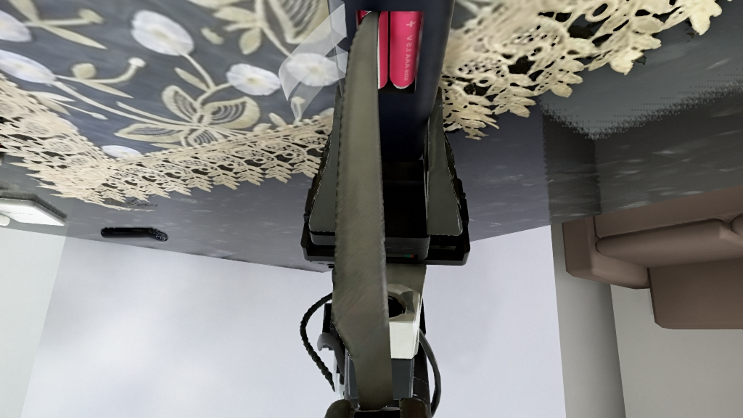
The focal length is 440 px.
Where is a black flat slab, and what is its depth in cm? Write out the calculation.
Position in the image: (118, 237)
Edge pixels: (103, 236), (164, 236)
Span in the image = 164 - 103 = 61 px
True span ≈ 7.6 cm
Distance from the camera = focal length * true span / span in the image = 440 * 7.6 / 61 = 54.8 cm
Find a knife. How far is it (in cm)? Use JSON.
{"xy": [363, 231], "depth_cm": 11.2}
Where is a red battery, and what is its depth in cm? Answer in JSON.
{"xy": [398, 66], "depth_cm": 16.8}
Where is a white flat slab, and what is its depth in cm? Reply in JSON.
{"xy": [31, 213], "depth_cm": 47.3}
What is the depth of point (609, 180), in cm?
33.7
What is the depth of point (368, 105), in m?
0.127
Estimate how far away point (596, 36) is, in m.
0.180
